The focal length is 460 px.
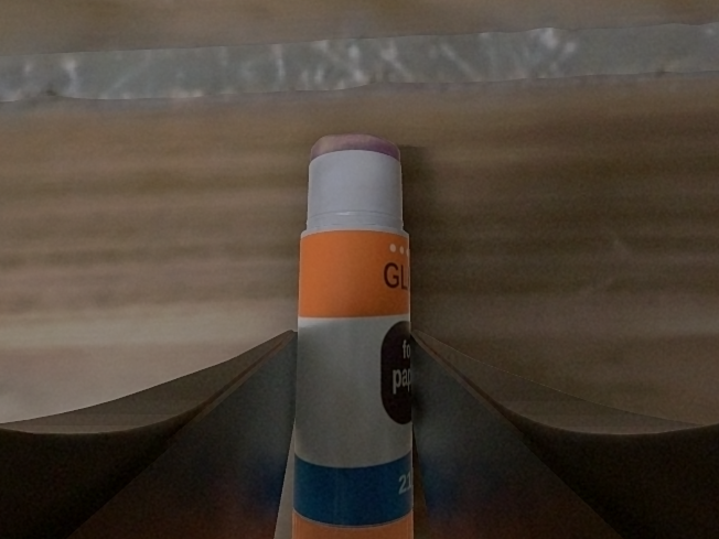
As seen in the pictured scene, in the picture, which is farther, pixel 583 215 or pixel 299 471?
pixel 583 215

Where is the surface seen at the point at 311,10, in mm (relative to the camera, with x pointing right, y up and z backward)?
(-16, 85, -149)

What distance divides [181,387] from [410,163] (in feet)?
0.337

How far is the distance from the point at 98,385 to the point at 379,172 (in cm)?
10.0

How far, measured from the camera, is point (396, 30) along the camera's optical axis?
0.485 ft

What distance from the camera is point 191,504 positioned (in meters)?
0.047

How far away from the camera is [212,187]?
0.462ft

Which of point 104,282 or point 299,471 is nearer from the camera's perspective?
point 299,471

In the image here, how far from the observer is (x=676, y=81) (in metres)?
0.146

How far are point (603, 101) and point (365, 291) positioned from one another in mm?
104

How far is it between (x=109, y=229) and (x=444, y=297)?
0.103 m

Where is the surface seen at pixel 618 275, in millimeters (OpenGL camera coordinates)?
(76, -1, -137)

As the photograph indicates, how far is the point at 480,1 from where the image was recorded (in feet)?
0.490

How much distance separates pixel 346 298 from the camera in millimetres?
102

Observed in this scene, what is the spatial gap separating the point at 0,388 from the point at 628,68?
0.698 ft

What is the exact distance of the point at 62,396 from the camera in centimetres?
13.3

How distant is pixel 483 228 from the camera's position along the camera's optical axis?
0.139 metres

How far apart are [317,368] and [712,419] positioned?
4.49 inches

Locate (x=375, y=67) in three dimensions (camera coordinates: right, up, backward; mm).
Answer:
(5, 65, -146)

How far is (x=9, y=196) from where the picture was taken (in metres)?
0.141
